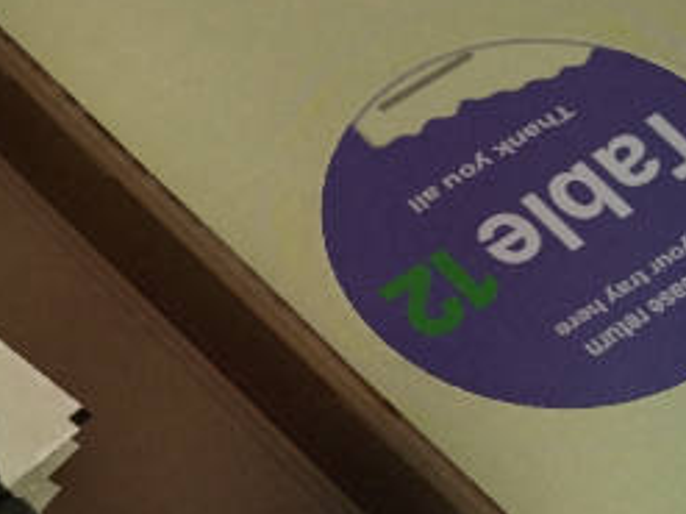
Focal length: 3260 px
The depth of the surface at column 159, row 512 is 29.9 inches.
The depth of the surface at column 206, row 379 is 30.8 inches.
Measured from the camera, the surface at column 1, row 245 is 31.4 inches away.
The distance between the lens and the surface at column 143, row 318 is 31.1 inches.
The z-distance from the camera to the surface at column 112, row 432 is 30.4 inches.
